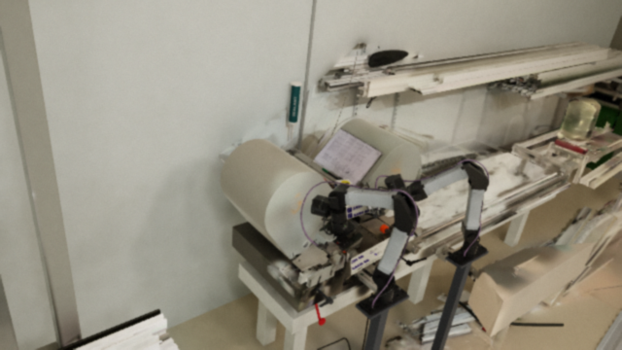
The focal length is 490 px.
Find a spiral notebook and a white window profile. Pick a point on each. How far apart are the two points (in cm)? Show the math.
Spiral notebook: pixel (350, 164), depth ≈ 228.8 cm
White window profile: pixel (360, 264), depth ≈ 192.9 cm
Offset across the image ≈ 40.3 cm
Depth offset = 228.8 − 192.9 = 35.9 cm
Total distance = √(offset across the image² + depth offset²) = √(40.3² + 35.9²) = 54.0 cm
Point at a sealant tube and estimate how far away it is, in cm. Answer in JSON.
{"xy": [295, 89], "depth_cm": 256.5}
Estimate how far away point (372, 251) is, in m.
2.009
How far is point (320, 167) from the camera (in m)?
2.359
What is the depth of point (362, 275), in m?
2.163
